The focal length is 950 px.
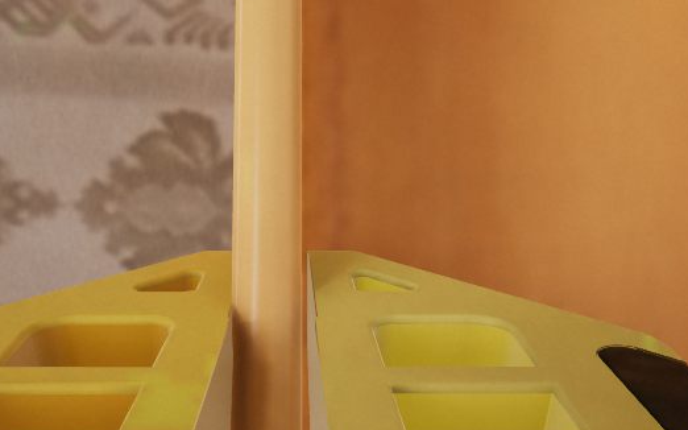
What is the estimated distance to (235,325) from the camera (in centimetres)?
7.7

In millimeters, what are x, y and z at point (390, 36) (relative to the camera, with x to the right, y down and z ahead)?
(8, -29, 154)

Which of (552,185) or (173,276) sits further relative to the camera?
(552,185)

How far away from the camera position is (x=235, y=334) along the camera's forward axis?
0.252 feet

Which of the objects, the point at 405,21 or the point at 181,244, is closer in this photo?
the point at 405,21

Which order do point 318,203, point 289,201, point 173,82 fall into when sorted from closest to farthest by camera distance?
point 289,201, point 318,203, point 173,82

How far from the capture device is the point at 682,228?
157 millimetres

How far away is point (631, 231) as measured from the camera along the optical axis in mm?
155

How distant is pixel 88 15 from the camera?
11.76 inches

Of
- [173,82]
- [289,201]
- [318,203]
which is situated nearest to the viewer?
[289,201]

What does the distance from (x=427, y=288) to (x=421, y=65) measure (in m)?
0.079

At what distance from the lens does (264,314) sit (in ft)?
0.250

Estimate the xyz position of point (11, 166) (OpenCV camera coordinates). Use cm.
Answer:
(-10.9, -1.6, 30.6)

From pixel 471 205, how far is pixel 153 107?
0.603ft

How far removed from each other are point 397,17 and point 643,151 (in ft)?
0.152

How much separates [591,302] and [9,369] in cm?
10.8

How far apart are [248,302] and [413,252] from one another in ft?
0.242

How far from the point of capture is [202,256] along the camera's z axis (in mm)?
91

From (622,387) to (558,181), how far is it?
0.312 feet

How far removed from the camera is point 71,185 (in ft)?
1.024

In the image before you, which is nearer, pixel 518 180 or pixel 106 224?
pixel 518 180

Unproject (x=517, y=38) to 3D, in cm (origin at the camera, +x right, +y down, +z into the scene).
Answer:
(2.9, -2.9, 15.8)

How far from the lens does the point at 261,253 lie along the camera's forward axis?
77 mm
